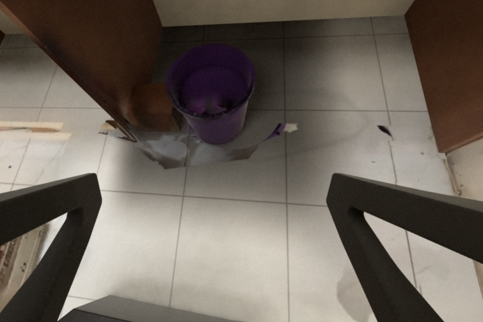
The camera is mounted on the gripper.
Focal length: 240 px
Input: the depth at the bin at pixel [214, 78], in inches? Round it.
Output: 37 inches
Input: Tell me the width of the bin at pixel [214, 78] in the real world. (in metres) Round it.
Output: 0.29 metres
